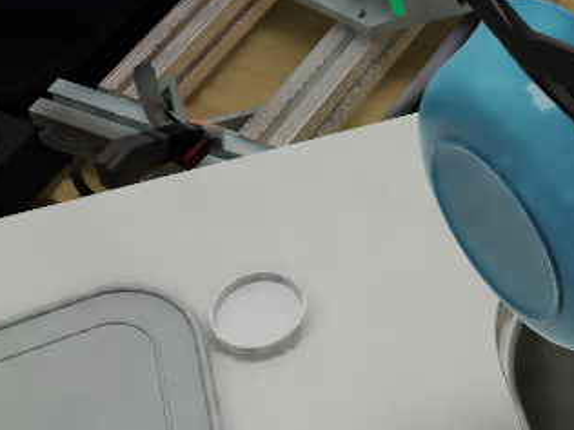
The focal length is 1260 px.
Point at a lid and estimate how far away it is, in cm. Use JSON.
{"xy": [246, 318], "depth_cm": 55.4}
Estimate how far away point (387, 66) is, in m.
0.940
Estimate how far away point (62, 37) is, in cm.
102.1
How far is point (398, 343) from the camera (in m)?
0.536
